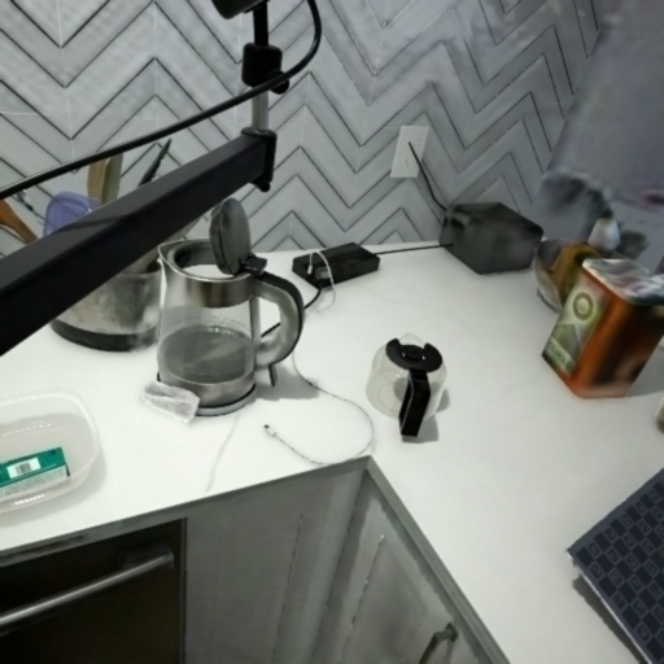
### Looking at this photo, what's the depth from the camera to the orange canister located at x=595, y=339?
approximately 97.4 centimeters

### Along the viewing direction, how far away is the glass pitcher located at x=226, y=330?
approximately 76.6 centimeters

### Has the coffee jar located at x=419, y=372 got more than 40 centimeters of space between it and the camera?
yes

